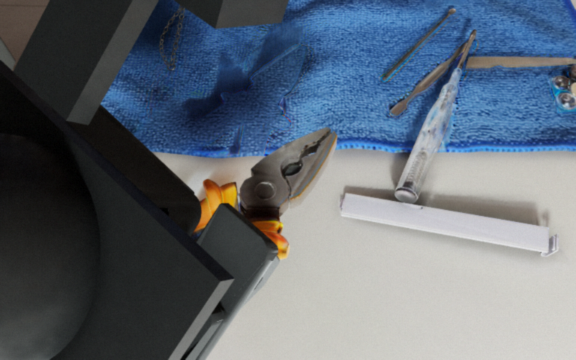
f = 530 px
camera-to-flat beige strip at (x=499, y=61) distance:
33.9 cm
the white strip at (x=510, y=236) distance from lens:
27.1 cm
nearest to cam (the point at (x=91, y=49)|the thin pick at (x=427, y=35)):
the point at (x=91, y=49)
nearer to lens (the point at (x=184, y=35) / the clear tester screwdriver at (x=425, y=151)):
the clear tester screwdriver at (x=425, y=151)
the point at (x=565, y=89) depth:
32.6 cm
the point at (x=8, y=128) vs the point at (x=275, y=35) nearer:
the point at (x=8, y=128)
